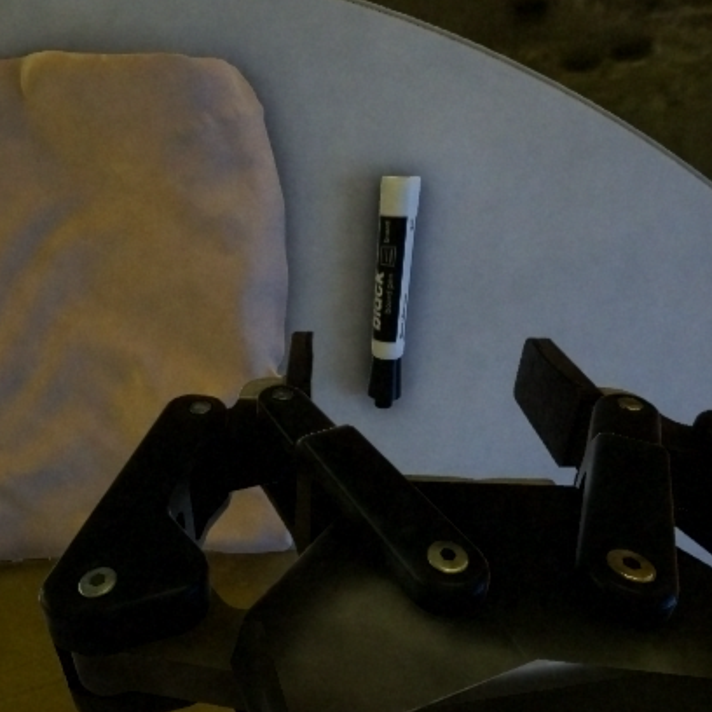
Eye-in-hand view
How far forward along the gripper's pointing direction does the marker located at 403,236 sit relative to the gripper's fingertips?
4.1 inches.

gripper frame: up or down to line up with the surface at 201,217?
Up.

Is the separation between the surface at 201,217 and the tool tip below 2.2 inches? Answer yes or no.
No.

